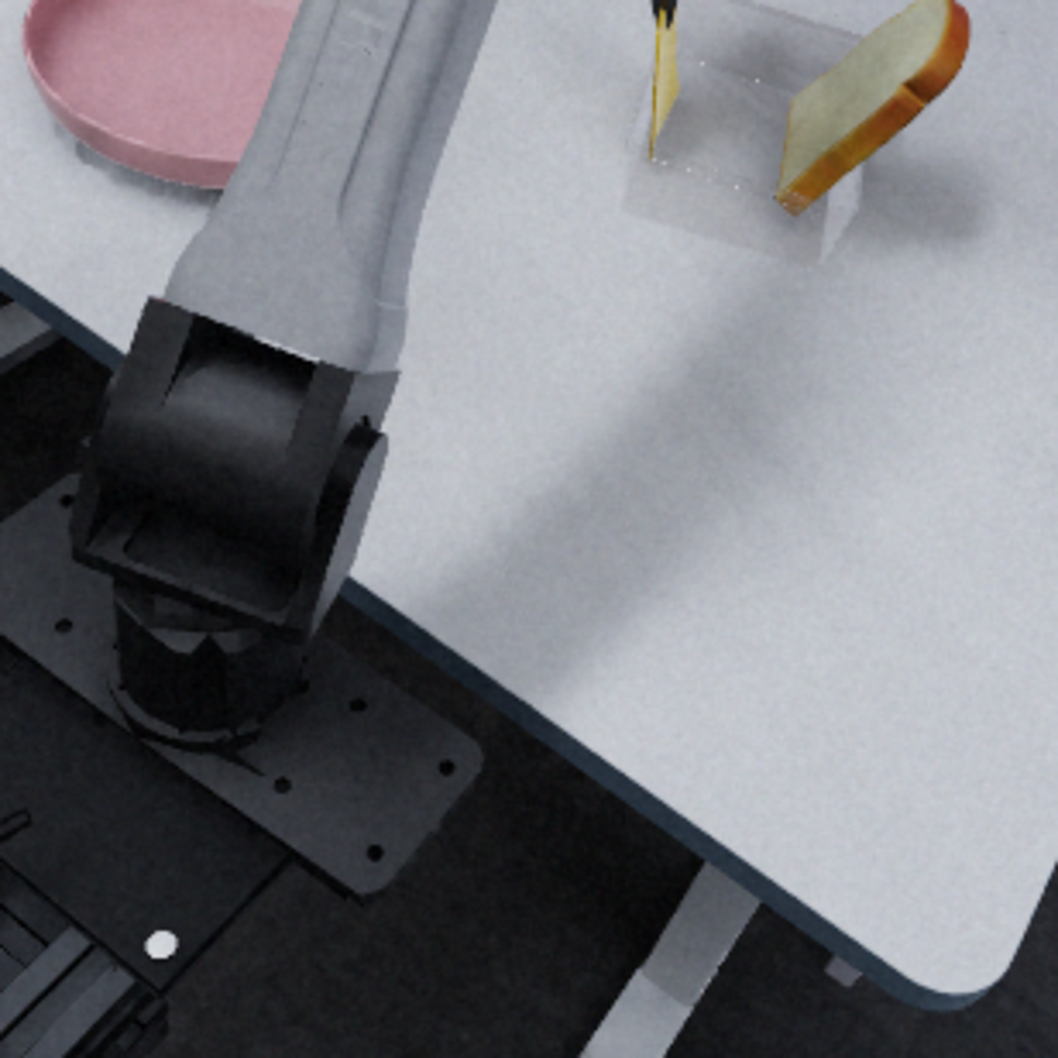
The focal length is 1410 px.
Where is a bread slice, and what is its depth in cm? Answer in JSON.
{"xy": [833, 125], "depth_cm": 82.0}
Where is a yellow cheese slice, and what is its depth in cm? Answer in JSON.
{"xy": [671, 87], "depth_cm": 88.2}
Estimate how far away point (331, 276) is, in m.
0.42
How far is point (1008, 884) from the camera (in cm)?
57.6
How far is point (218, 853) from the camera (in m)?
0.47
